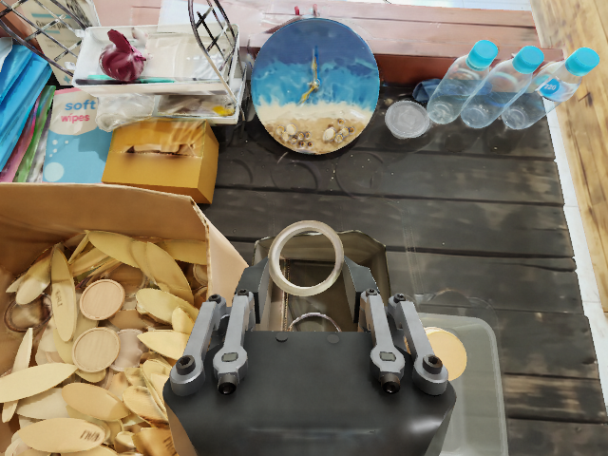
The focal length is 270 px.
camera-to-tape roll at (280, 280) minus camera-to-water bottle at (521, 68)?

around -17.6 cm

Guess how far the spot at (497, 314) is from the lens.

around 37.9 cm

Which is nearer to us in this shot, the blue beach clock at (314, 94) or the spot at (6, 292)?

the spot at (6, 292)

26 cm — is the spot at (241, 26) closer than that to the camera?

no

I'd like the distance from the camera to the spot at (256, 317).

around 14.5 cm

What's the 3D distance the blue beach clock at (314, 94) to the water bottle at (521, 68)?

around 27.8 cm

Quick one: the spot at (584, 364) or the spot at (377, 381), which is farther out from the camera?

the spot at (584, 364)

